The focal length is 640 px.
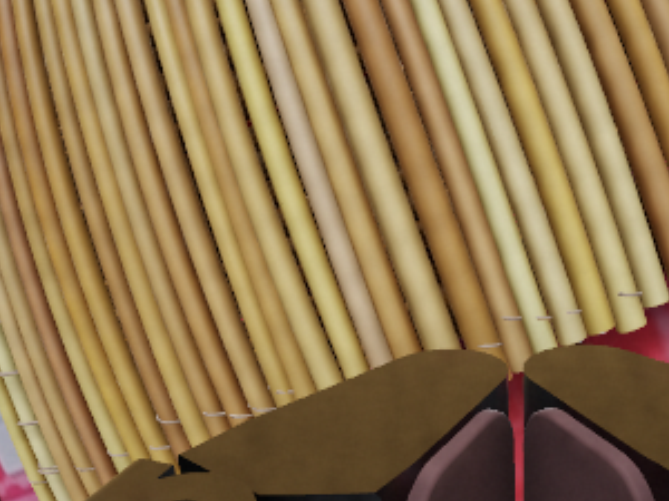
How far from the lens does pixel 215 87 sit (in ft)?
0.499

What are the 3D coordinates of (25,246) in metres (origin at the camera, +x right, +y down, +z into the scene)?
(-0.088, -0.002, 0.169)

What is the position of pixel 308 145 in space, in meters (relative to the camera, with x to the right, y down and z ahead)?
(-0.006, -0.024, 0.149)

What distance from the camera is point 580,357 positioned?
3.94 inches

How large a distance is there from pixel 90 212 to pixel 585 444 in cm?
13.5

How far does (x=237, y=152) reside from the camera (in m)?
0.152

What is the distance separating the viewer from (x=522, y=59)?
13.7 cm

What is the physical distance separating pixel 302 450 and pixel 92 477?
4.62 inches

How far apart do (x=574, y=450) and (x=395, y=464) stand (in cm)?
2.5

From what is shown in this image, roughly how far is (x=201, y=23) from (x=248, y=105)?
25mm

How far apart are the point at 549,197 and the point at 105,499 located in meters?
0.109

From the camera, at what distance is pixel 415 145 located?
0.466ft

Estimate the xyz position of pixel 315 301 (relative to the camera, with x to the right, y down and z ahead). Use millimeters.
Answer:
(-5, 12, 152)

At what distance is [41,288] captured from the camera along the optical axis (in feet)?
0.556

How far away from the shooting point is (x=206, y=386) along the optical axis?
159 mm

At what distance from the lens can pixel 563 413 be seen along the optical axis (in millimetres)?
85

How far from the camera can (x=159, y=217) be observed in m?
0.157

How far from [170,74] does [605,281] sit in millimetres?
116
